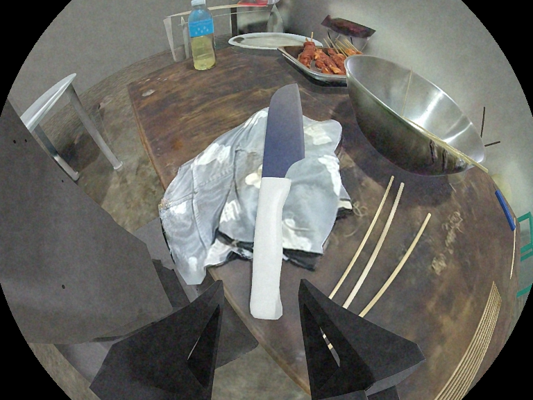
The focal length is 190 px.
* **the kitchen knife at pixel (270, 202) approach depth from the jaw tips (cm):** 6.7
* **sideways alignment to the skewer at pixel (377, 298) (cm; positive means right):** 10.7
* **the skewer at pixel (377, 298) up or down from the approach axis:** down
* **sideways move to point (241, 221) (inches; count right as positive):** -0.7
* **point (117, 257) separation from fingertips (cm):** 24.2
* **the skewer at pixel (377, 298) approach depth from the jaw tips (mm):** 21
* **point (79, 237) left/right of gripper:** left
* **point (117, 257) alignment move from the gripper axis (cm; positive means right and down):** -21.2, 6.4
